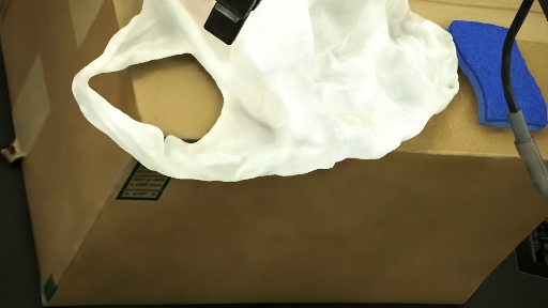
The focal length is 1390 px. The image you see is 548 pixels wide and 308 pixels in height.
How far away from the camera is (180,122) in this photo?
42.93 inches

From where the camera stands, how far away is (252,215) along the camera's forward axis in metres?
1.21

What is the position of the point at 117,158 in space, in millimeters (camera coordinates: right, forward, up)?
(-126, 1113, -4)

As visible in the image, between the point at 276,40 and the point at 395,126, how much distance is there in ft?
0.50

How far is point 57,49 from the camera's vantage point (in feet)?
4.12

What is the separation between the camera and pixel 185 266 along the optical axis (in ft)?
4.11

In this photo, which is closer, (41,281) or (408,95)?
(408,95)

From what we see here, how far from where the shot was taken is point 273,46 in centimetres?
102.4

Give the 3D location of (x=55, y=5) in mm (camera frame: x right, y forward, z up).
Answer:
(-200, 1267, 135)

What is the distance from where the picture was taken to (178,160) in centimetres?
106.2

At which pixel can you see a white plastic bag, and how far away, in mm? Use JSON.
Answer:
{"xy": [280, 116], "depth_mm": 1086}

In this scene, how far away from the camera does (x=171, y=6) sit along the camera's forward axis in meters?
1.12

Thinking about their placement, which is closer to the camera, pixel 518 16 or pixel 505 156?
pixel 518 16

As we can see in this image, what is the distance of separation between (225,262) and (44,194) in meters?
0.18

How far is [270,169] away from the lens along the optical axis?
42.19 inches

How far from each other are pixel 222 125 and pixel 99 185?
126mm

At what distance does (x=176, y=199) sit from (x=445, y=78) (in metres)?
0.27
